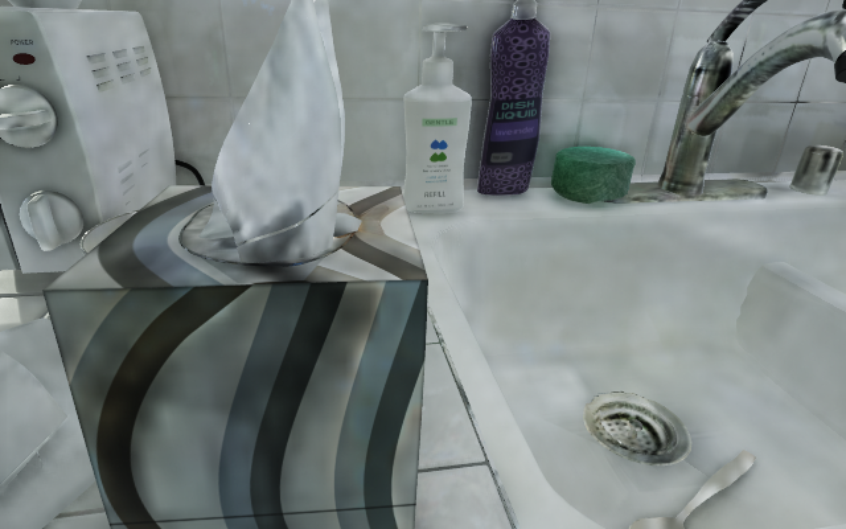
Input: the green sponge, width
1) 28.3 cm
2) 48.6 cm
3) 16.5 cm
4) 9.6 cm
Output: 4)
Input: Give me the range from the camera to the white crumpled sheet.
1) 61.0 cm
2) 15.4 cm
3) 30.7 cm
Output: 2)
Input: I need the actual distance from the white crumpled sheet at 258,171 to the soap dispenser bottle at 443,188, not the on-screen one.
1) 421.8 cm
2) 95.5 cm
3) 45.5 cm
4) 200.8 cm
Output: 3)
